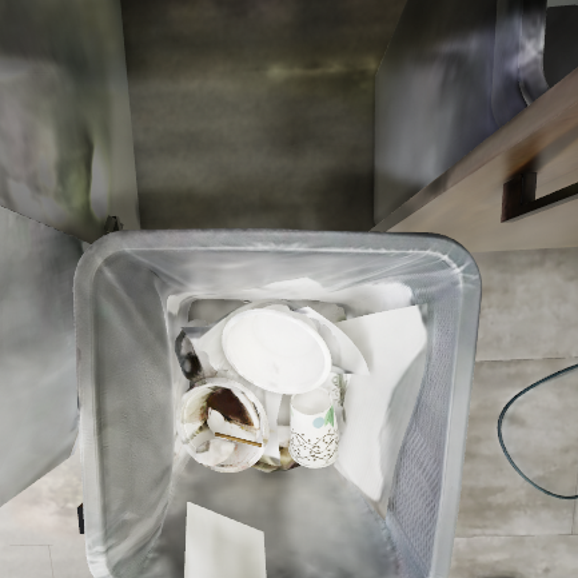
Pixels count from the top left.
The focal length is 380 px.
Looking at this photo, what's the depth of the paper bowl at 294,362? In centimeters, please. The depth of the paper bowl at 294,362 is 56.2cm.
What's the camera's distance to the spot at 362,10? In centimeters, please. The camera is separated from the spot at 362,10 by 98.6cm.
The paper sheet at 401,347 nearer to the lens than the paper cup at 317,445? yes
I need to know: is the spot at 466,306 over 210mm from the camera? yes
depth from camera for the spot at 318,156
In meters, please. From the viewpoint of this photo, the spot at 318,156 is 0.955m away.
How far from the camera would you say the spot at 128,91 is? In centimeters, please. From the viewpoint of this photo, the spot at 128,91 is 93.1cm away.
